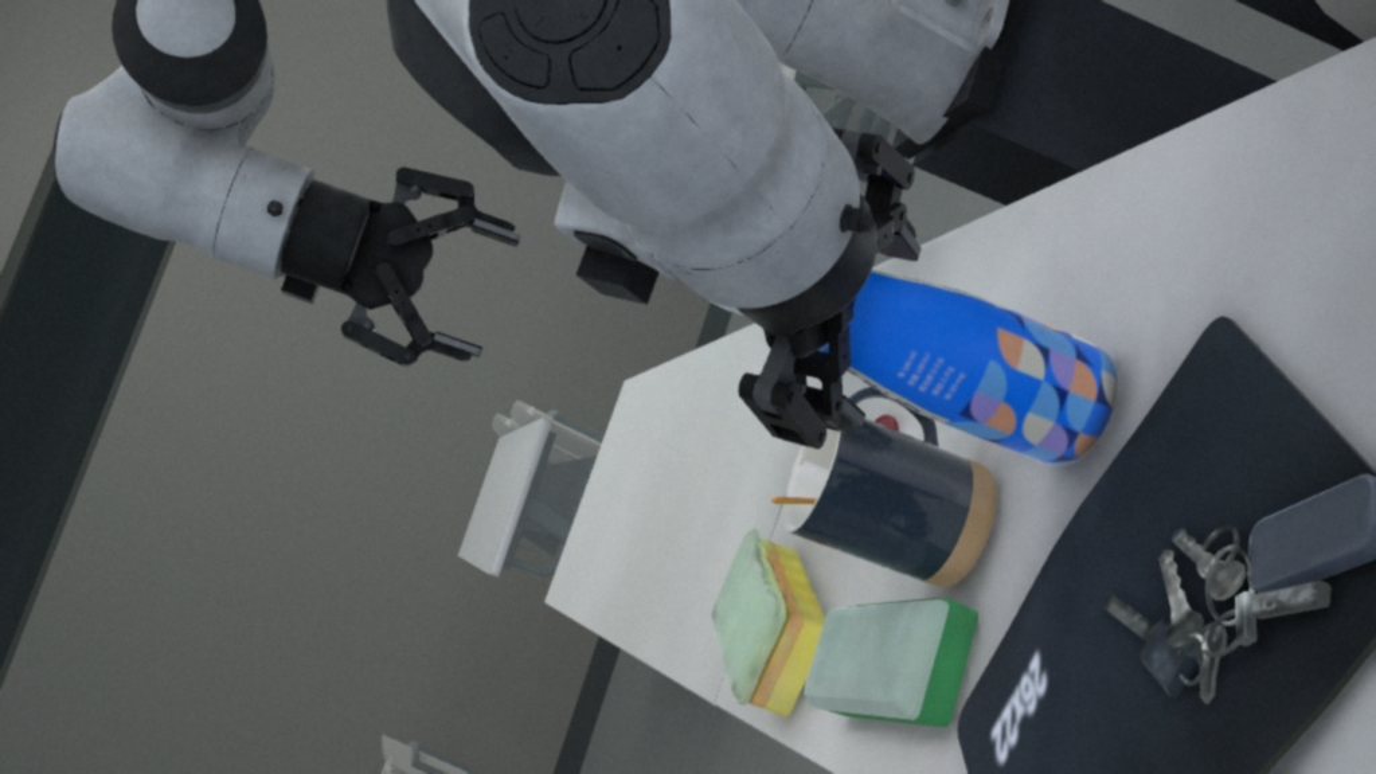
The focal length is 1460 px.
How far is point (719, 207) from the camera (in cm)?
52.1
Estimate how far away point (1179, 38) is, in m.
1.192
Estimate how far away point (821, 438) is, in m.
0.694
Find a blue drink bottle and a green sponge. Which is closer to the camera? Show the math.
Blue drink bottle: pixel (981, 346), depth ≈ 72.6 cm
Green sponge: pixel (860, 644), depth ≈ 86.5 cm
Comparison: 72.6 < 86.5
Answer: blue drink bottle
